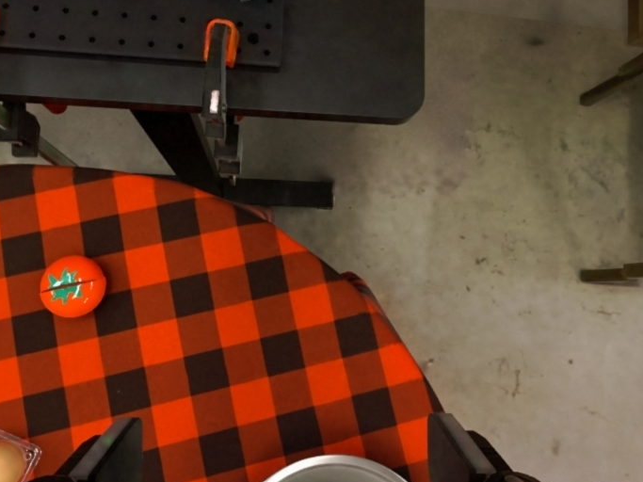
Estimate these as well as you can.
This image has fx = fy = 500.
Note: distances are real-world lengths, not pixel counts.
- How far are the point at [243, 299] and the point at [179, 207] from each other?
- 12.0 cm.
- How far are the point at [122, 473] and the red tomato at [64, 269] from each other?
- 38.5 cm.
- How far are the point at [368, 323] and the point at [112, 303] from each other?
- 26.7 cm.
